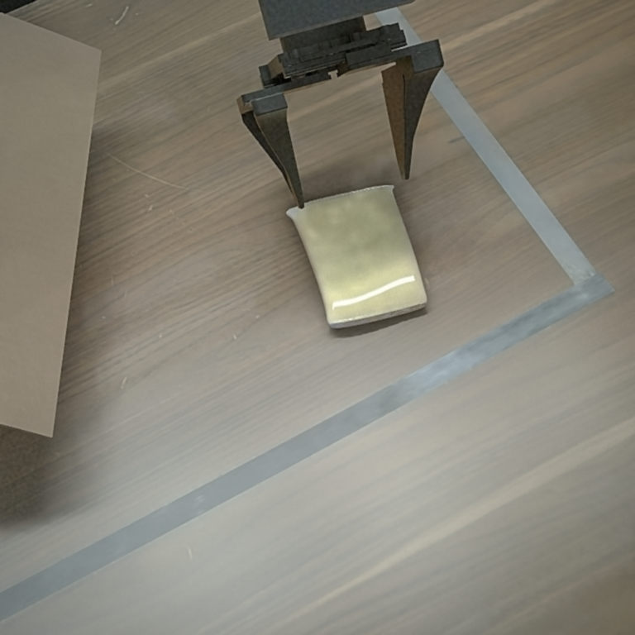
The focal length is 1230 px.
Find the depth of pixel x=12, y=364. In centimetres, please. Roughly 76.0 centimeters.
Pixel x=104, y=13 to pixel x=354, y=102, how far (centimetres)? Straight line: 22.9 centimeters.
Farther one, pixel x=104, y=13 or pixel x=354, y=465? Pixel x=104, y=13 is more distant.
